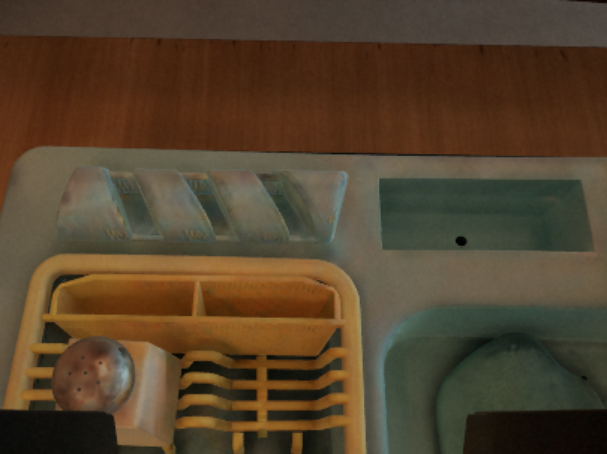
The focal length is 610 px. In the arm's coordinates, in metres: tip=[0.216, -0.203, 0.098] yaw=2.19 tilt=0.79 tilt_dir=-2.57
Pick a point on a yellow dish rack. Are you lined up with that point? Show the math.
Yellow dish rack: at (222, 301)
Going straight down, the gripper lands at: (280, 448)
Offset right in the picture ≈ -0.026 m
Offset up in the picture ≈ 0.055 m
Picture right, in the arm's axes = (cos(yaw), sin(yaw)) = (cos(2.19), sin(2.19)) = (-0.580, 0.814)
Picture up, in the arm's axes = (-sin(yaw), cos(yaw)) = (-0.814, -0.580)
Move = offset right × picture right + offset up × picture up = -0.026 × (-0.580, 0.814) + 0.055 × (-0.814, -0.580) = (-0.030, -0.053) m
New position = tip + move = (0.216, -0.203) + (-0.030, -0.053) = (0.186, -0.256) m
Length of the move = √((-0.030)² + (-0.053)²) = 0.061 m
Lined up (within 0.02 m)? 0.061 ≥ 0.02, so no
